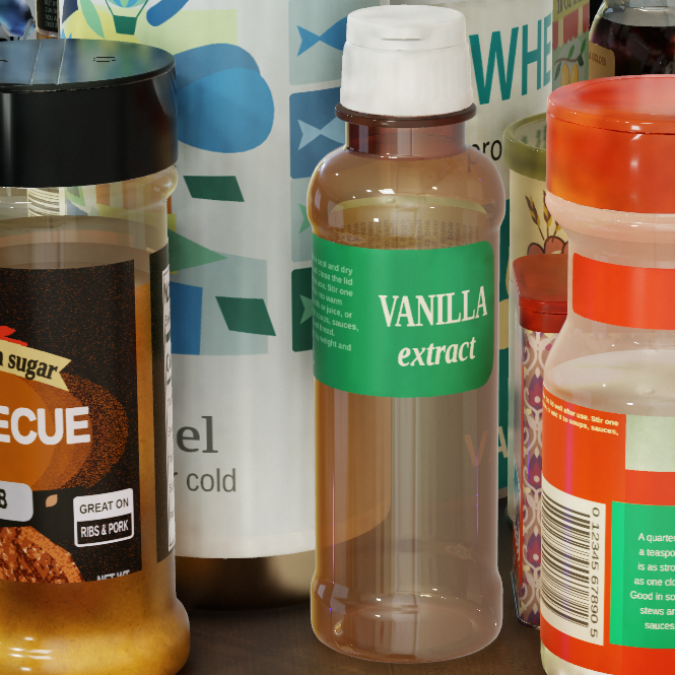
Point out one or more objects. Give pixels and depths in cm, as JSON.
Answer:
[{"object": "seasoning jar", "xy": [88, 587], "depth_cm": 68.6}, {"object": "small bottle", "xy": [625, 386], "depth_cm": 66.5}]

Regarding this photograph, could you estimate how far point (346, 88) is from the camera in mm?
693

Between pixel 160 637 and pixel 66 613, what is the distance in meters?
0.024

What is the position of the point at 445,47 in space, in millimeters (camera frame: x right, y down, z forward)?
(23, -63, 686)

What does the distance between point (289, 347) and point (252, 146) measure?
0.048 metres

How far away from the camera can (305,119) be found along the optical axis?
71.6cm

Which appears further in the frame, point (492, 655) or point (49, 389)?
point (492, 655)

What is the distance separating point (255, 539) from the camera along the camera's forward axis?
738 mm

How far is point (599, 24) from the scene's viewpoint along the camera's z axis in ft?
3.473

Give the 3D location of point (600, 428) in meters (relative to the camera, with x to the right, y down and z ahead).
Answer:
(0.056, 0.019, 0.669)

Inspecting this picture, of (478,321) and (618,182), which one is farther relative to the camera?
(478,321)

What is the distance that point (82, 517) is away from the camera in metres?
0.681

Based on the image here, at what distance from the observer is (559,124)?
26.09 inches

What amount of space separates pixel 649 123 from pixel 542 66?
0.553ft

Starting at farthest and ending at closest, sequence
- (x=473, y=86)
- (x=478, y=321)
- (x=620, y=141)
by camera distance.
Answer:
1. (x=473, y=86)
2. (x=478, y=321)
3. (x=620, y=141)

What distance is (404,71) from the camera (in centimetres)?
68.4

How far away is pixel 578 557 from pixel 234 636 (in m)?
0.093

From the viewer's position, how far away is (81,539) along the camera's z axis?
682 millimetres
